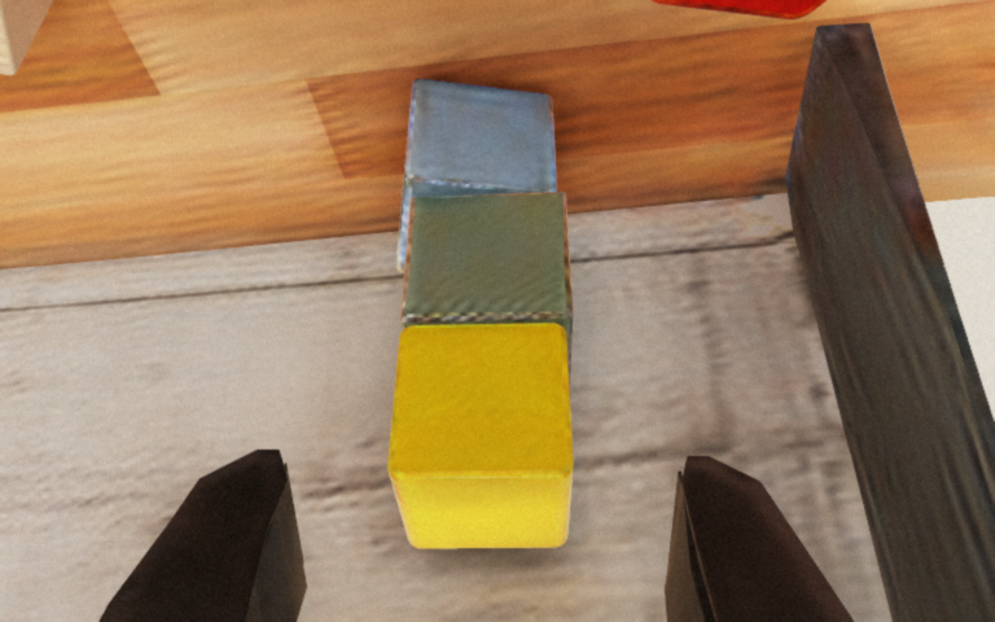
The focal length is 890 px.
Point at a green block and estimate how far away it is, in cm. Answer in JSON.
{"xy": [451, 235], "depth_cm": 16.3}
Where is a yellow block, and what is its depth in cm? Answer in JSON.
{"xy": [499, 401], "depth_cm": 14.3}
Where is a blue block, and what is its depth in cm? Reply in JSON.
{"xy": [473, 158], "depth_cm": 17.2}
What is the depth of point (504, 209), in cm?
16.6
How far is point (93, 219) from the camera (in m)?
0.221
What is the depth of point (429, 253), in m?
0.161
